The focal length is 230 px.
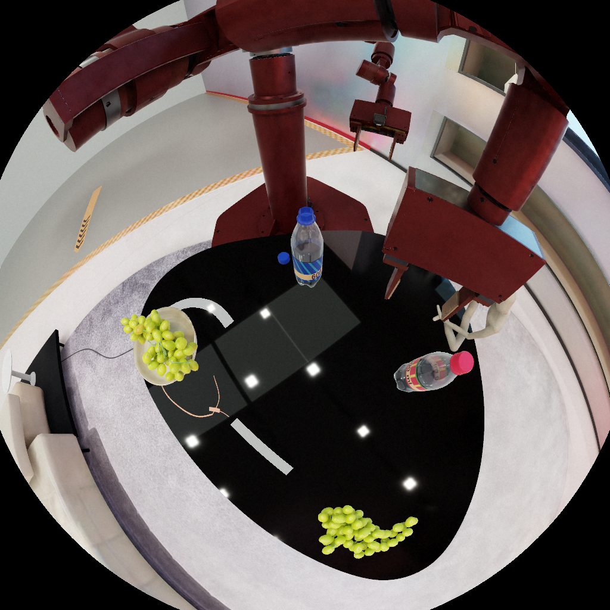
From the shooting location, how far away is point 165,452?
701 millimetres

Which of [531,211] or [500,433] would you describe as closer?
[500,433]

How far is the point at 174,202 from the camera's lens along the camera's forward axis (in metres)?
1.274

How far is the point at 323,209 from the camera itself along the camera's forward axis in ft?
2.773

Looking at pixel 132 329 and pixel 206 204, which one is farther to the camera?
pixel 206 204

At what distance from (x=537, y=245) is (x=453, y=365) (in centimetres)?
18.8

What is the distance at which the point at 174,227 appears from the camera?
1.175 m

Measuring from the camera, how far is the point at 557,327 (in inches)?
30.88

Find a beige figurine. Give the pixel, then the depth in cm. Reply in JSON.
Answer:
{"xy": [492, 320], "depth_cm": 35.1}

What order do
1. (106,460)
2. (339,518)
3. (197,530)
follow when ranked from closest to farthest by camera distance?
1. (339,518)
2. (197,530)
3. (106,460)

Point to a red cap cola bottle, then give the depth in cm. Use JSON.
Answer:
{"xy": [432, 373], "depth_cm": 29.2}

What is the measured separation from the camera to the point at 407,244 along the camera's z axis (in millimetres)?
177

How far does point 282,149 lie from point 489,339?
1.166 meters

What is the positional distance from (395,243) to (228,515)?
1.070 meters

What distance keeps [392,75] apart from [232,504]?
1524 mm

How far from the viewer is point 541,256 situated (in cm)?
11.2

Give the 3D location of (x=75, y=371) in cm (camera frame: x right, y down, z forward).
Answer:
(-138.8, 40.2, 82.5)

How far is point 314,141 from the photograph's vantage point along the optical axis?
149.5 cm

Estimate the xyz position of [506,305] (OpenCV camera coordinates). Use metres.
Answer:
(0.366, 0.001, 0.298)
